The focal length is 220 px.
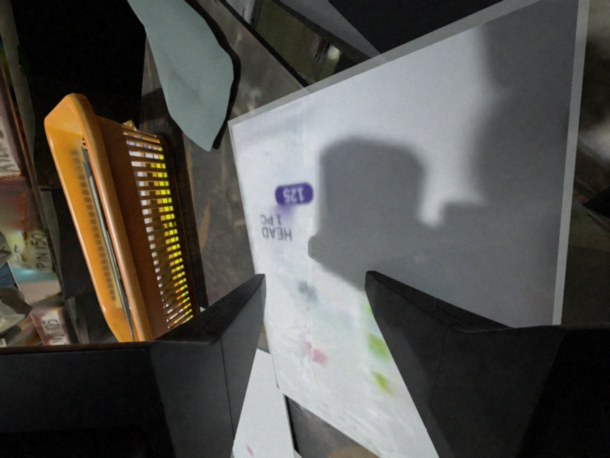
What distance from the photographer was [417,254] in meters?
0.094

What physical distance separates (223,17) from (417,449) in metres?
0.262

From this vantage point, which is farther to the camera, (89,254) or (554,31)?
(89,254)

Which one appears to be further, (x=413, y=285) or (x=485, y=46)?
(x=413, y=285)

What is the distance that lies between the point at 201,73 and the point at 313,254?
0.429ft

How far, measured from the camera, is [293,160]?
122 mm

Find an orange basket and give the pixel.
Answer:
[68,116]

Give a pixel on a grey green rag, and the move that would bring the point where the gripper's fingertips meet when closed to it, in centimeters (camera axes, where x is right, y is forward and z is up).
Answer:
(188, 61), offset (-8.0, 3.5, 13.3)

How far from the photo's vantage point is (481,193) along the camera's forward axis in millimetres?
77

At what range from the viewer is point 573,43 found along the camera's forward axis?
5.9 cm

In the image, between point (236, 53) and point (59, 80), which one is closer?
point (236, 53)

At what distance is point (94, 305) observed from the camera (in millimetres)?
604

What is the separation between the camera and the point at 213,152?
0.563 feet

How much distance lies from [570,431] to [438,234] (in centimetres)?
6.0

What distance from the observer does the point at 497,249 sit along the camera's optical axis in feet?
0.256

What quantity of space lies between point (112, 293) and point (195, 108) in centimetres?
31.2

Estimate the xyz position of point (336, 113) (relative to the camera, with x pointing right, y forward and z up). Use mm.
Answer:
(14, 102, 52)

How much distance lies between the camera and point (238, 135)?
145 millimetres

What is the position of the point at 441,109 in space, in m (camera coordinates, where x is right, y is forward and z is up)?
(0.048, 0.079, 0.042)
